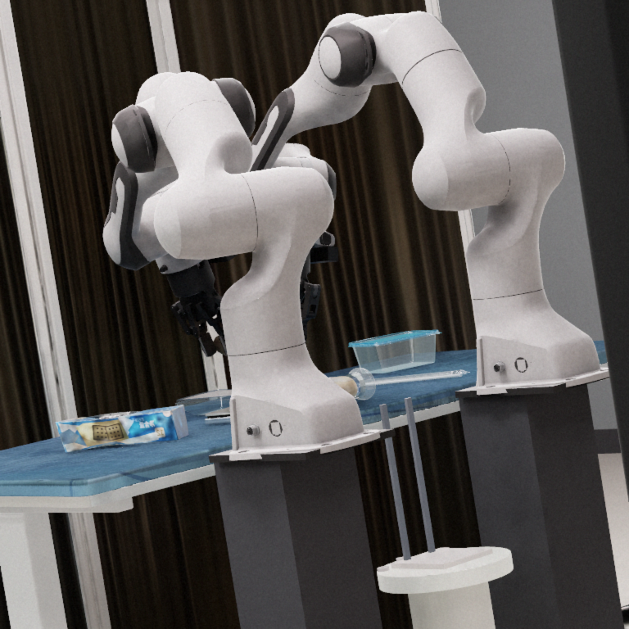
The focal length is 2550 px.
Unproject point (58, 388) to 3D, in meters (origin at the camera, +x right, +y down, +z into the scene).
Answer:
(-0.442, 0.128, 4.403)

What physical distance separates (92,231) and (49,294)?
0.603ft

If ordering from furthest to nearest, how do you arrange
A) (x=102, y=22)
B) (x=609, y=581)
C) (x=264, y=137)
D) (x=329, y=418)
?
(x=102, y=22) > (x=264, y=137) > (x=609, y=581) > (x=329, y=418)

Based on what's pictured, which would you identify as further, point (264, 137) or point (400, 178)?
point (400, 178)

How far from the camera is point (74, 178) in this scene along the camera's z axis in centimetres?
450.3

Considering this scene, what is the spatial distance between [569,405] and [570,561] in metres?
0.24

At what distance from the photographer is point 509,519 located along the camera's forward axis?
3.88 metres

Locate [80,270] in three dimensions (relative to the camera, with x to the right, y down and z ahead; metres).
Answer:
(-0.412, -0.077, 4.491)

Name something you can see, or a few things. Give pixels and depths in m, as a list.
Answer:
- blue long package (82, 435): 3.981 m
- clear wrapped straw (443, 374): 4.209 m
- clear food container (388, 355): 4.474 m

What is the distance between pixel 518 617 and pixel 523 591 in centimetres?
4.6

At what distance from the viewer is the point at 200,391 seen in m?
4.77

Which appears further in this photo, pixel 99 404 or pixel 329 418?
pixel 99 404

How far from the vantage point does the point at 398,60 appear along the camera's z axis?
3965mm

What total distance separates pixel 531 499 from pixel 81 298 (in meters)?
1.02

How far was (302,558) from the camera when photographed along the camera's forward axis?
11.493ft

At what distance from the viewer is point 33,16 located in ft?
14.60

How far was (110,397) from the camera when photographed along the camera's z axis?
452.9cm

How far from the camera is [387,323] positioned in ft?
15.88
